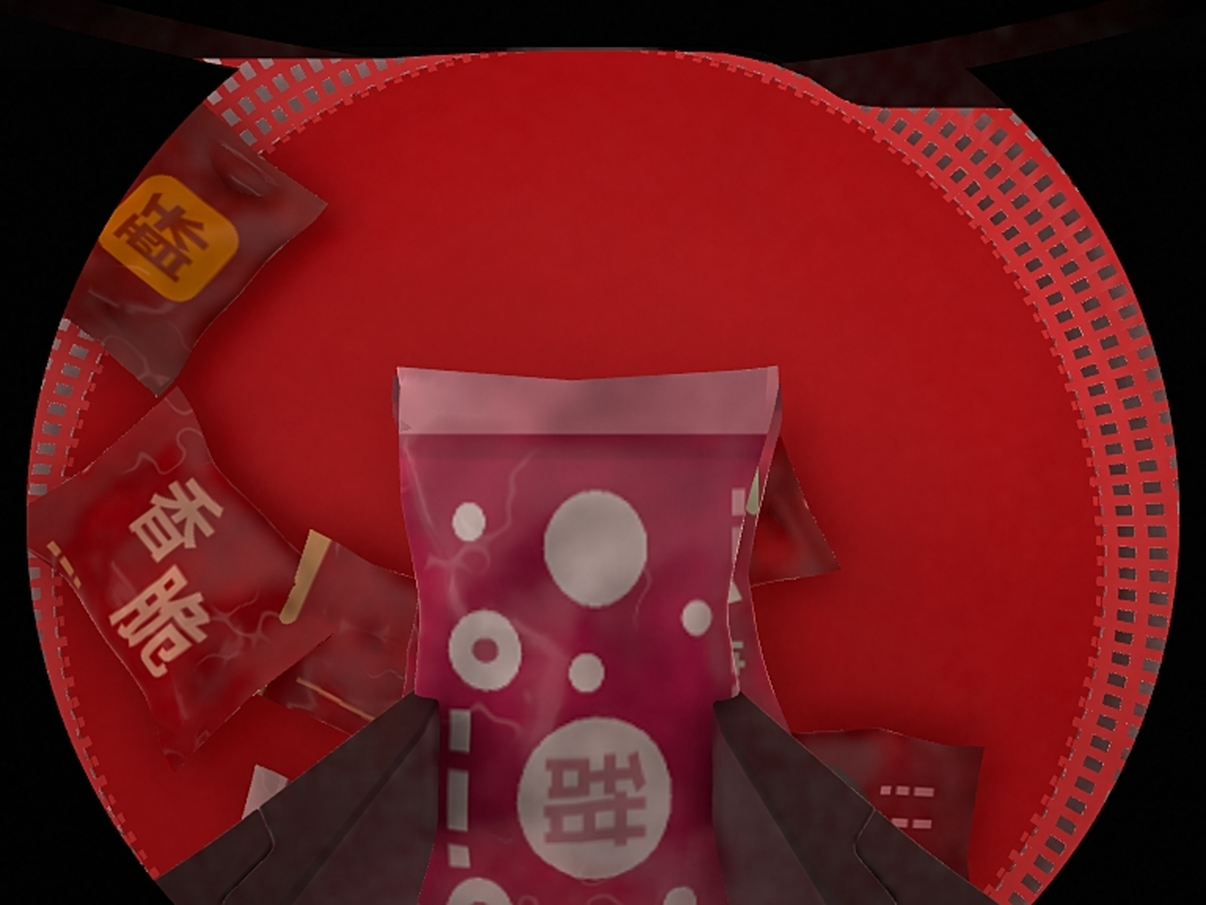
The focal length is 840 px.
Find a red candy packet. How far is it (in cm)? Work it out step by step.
Location: (179, 531)
Edge pixels: (91, 465), (257, 691)
Apparent span = sqrt((257 - 91)^2 + (691 - 465)^2) = 280 px
Physical span: about 6.1 cm
Depth = focal length * physical span / apparent span = 840 * 6.1 / 280 = 18.3 cm
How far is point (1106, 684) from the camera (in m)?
0.178
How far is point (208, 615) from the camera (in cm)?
16.7
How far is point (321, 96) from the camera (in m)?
0.203
